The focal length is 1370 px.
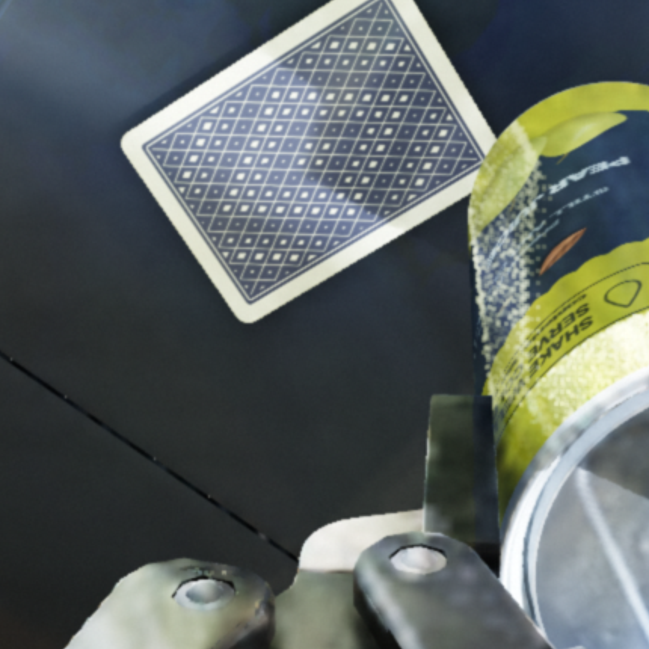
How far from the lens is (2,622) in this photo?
433mm

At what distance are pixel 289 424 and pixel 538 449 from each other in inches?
10.28

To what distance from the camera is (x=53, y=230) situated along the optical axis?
0.39 meters

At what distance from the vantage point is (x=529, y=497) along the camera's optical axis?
5.48 inches

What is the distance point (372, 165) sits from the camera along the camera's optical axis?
0.37m

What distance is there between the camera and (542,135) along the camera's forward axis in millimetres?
240

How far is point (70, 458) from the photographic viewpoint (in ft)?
1.35

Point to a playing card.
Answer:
(340, 103)

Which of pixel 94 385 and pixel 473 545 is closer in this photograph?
pixel 473 545

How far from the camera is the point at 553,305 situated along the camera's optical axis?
0.16m

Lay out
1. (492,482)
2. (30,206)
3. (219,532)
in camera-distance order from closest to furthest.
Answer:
(492,482), (30,206), (219,532)

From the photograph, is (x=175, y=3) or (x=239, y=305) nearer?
(x=175, y=3)

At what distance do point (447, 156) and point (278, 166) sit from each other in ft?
0.15

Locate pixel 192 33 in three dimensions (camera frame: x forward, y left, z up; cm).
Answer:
(36.7, 3.5, 7.7)

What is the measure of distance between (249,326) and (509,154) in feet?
0.52

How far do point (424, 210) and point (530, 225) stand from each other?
176 mm

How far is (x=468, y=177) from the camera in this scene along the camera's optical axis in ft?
1.22

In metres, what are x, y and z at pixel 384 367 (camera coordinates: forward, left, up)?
(0.393, -0.017, -0.012)
